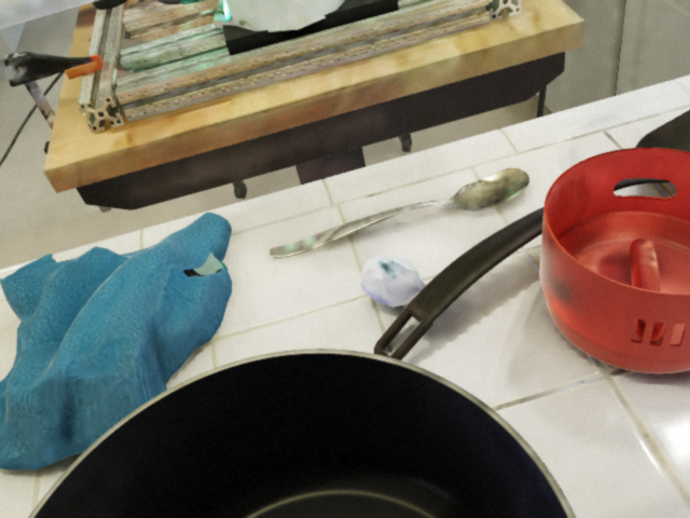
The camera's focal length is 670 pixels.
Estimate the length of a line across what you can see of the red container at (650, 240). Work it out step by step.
Physical span ≈ 13.7 cm
Opposite edges: (650, 148), (650, 373)
Span in the image = 373 − 148 = 225 px
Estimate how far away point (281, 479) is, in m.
0.305
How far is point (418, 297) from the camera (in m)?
0.418
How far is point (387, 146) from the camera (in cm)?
217.3
